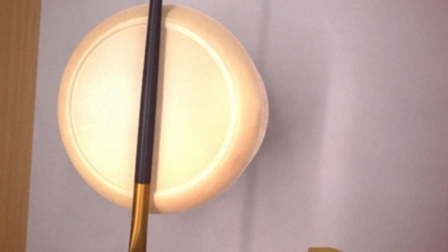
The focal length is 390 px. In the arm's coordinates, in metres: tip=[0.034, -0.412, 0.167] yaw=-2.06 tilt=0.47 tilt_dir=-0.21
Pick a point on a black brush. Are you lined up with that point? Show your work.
Black brush: pixel (144, 148)
Going straight down, the gripper lands at: (262, 165)
Gap right in the image ≈ -0.047 m
Gap up in the image ≈ 0.023 m
Image right, in the arm's axes = (cos(yaw), sin(yaw)) = (cos(-2.06), sin(-2.06)) = (-0.470, -0.883)
Image up, in the arm's axes = (-sin(yaw), cos(yaw)) = (0.883, -0.470)
Move = gap right * image right + gap up * image up = -0.047 * (-0.470, -0.883) + 0.023 * (0.883, -0.470) = (0.042, 0.031) m
New position = tip + move = (0.034, -0.412) + (0.042, 0.031) = (0.076, -0.381) m
Length of the move = sqrt(0.042^2 + 0.031^2) = 0.052 m
Lined up (within 0.02 m)? 0.052 >= 0.02, so no
